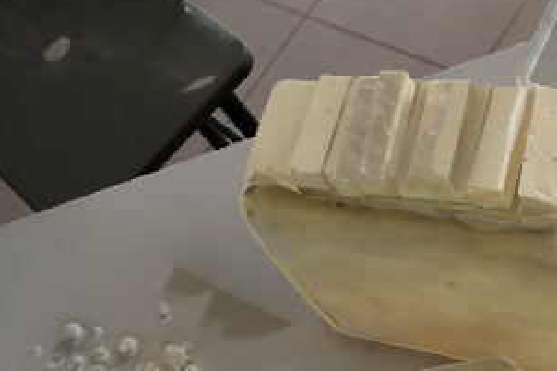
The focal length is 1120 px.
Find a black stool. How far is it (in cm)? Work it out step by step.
Pixel: (71, 83)
Edges: (6, 184), (187, 0)
Apparent size = √((187 - 6)² + (184 - 0)²) = 258 px
Actual size ≈ 27.6 cm
Depth = focal length × actual size / apparent size = 1120 × 27.6 / 258 = 119.8 cm
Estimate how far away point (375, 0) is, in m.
1.735
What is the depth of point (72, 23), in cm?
126.4
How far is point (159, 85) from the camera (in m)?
1.171
